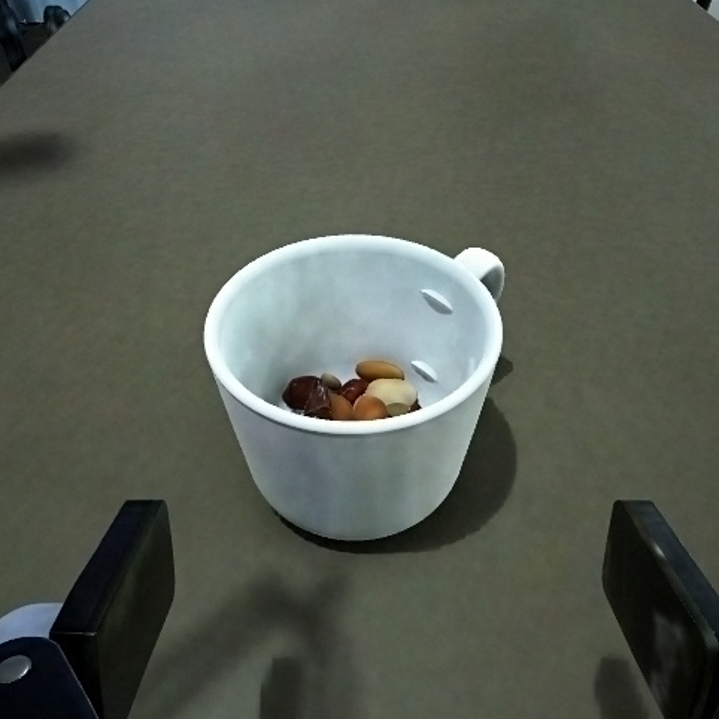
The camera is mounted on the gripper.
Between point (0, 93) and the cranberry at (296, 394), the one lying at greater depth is point (0, 93).
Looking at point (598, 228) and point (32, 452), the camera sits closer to point (32, 452).
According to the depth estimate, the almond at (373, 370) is 0.253 m from the camera.
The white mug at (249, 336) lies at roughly 0.224 m from the camera.
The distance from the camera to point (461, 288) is 0.213 m.
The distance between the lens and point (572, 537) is 0.224 m.
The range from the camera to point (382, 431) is 0.165 m.
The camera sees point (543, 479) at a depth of 0.242 m.
